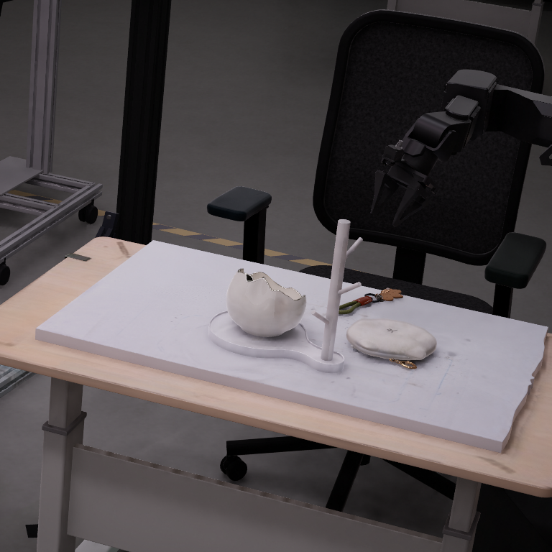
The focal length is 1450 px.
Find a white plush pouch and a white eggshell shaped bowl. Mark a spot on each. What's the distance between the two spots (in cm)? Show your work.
White plush pouch: at (371, 343), depth ≈ 243.0 cm
White eggshell shaped bowl: at (287, 305), depth ≈ 239.8 cm
Offset across the image ≈ 15.6 cm
Depth offset = 243.0 - 239.8 = 3.2 cm
Distance = √(offset across the image² + depth offset²) = √(15.6² + 3.2²) = 15.9 cm
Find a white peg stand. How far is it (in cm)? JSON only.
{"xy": [294, 338], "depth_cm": 245.4}
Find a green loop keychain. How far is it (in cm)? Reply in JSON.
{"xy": [387, 292], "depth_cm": 271.9}
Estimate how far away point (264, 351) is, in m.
2.394
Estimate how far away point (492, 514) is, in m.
2.918
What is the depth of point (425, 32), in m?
3.251
